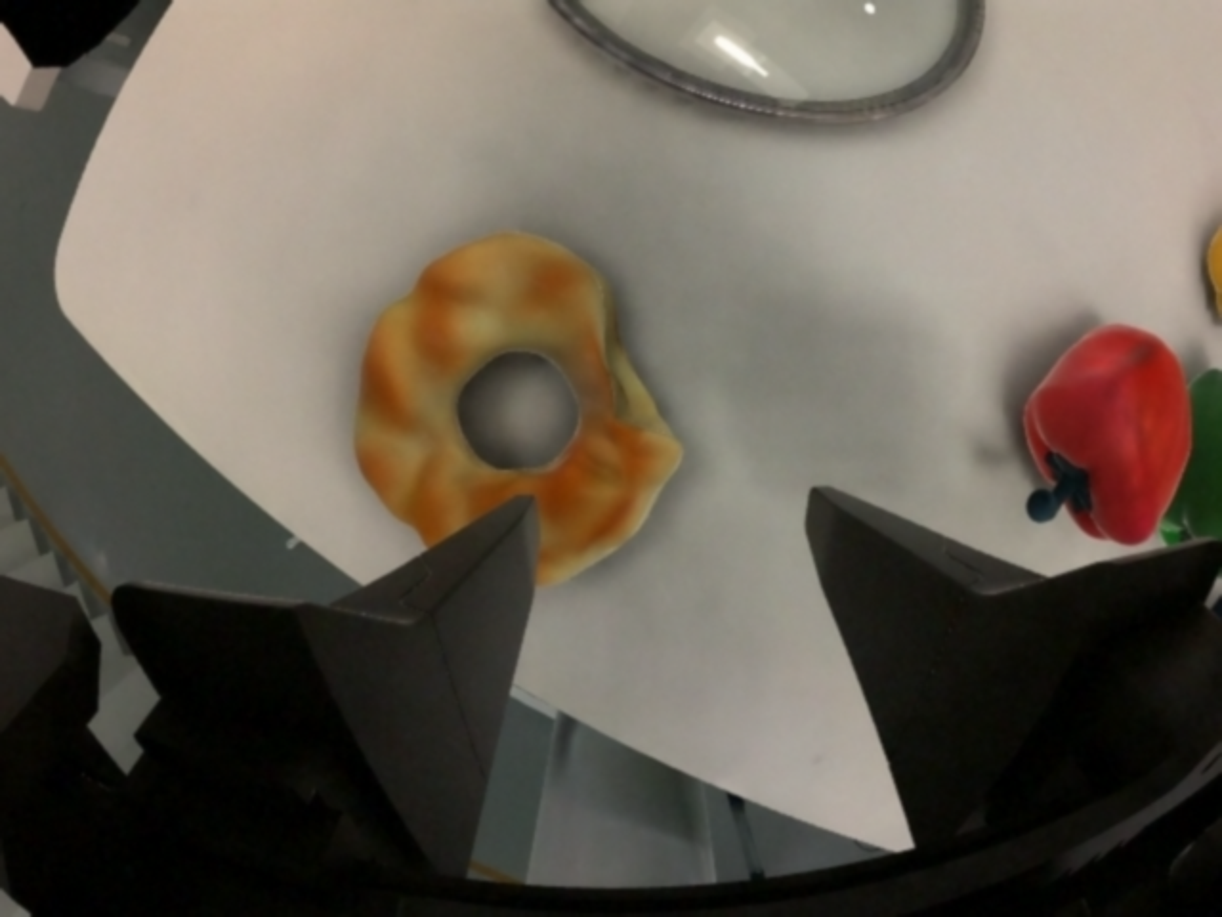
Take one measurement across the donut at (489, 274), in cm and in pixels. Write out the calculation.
True span ≈ 9.6 cm
Opposite edges: (400, 298), (634, 532)
Span in the image = √((634 - 400)² + (532 - 298)²) = 331 px
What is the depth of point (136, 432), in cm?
97.0
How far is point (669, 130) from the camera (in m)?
0.145
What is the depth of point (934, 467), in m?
0.170
